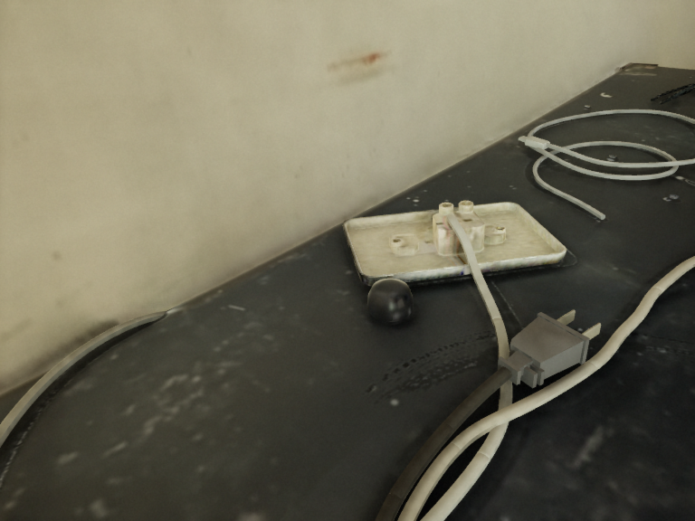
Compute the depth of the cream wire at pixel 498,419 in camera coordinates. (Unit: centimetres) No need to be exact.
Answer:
19 centimetres.
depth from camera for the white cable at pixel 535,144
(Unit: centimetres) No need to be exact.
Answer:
43 centimetres.
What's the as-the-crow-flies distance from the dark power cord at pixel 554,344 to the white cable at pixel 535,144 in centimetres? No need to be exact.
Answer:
27 centimetres.
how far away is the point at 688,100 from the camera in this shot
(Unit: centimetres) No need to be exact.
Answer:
53 centimetres.
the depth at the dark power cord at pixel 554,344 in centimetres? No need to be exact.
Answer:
21 centimetres.
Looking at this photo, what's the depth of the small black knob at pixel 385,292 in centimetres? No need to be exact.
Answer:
25 centimetres.
